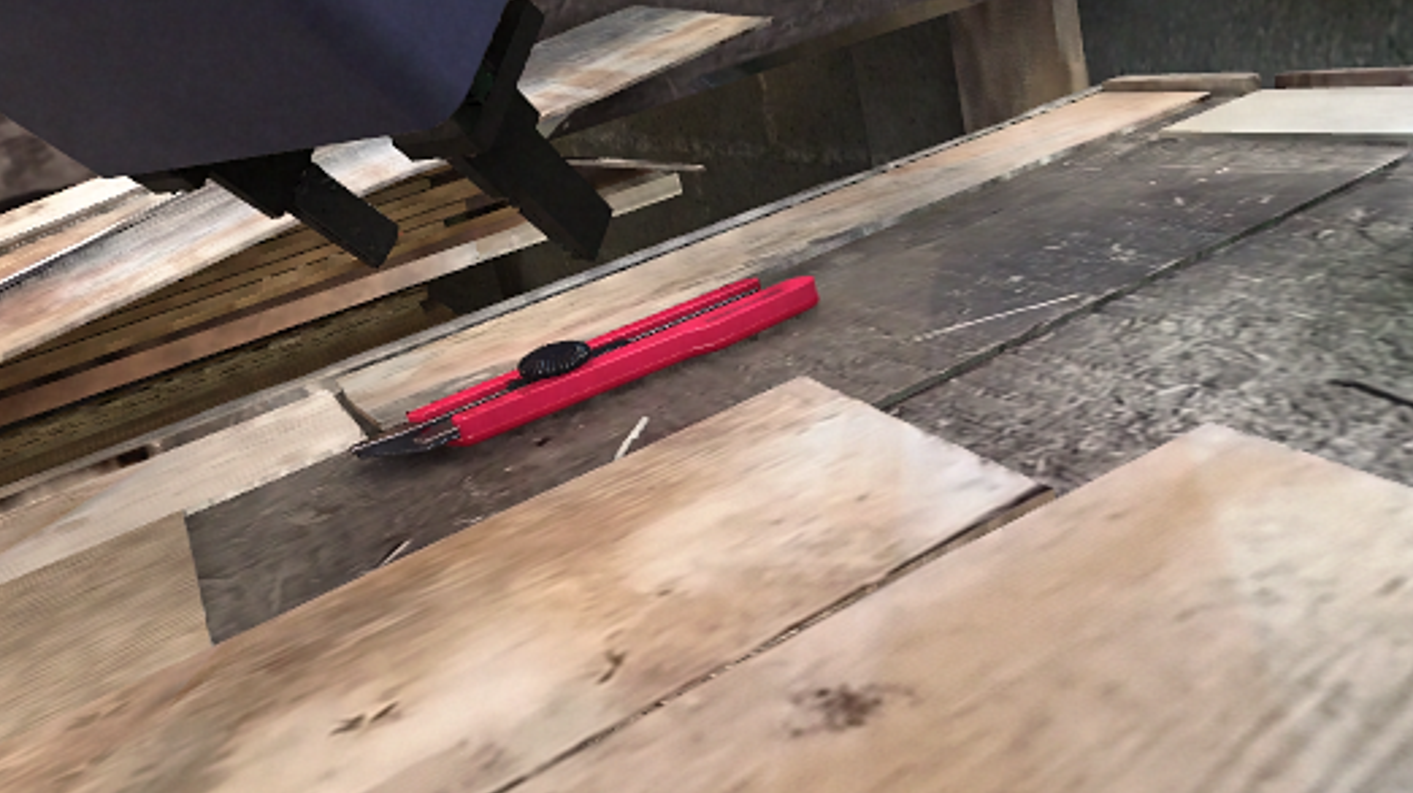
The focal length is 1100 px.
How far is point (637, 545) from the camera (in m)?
0.242
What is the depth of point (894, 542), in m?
0.218
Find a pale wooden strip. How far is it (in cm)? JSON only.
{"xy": [1270, 106], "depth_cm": 45.5}
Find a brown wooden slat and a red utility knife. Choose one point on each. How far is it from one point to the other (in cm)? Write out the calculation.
Brown wooden slat: pixel (52, 247), depth ≈ 43.1 cm
Red utility knife: pixel (648, 347), depth ≈ 34.6 cm
Offset in the image plane ≈ 23.4 cm
Depth offset = 43.1 - 34.6 = 8.5 cm
Distance = √(offset in the image plane² + depth offset²) = √(23.4² + 8.5²) = 24.9 cm
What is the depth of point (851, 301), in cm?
37.1
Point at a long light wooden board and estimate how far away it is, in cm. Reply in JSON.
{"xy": [17, 550], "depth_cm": 34.3}
